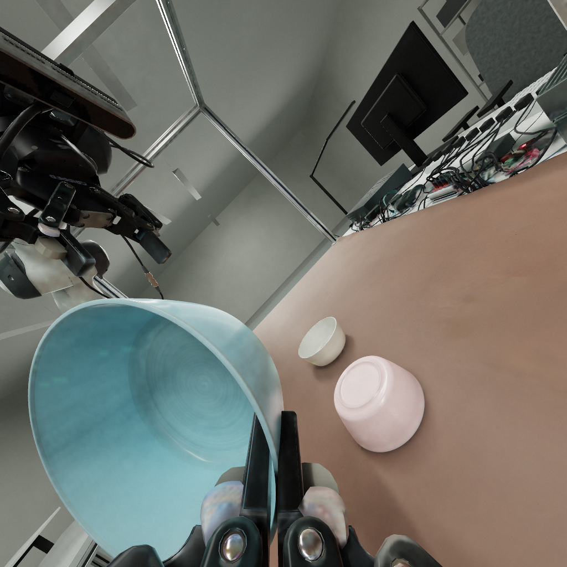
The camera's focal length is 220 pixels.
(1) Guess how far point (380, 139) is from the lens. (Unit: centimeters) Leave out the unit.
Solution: 119.3
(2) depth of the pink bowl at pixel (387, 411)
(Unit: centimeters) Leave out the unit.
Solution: 24.6
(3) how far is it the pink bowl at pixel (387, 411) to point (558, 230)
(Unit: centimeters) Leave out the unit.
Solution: 33.2
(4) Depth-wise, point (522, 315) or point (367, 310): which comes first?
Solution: point (522, 315)
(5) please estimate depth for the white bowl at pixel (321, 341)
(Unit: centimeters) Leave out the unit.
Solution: 55.1
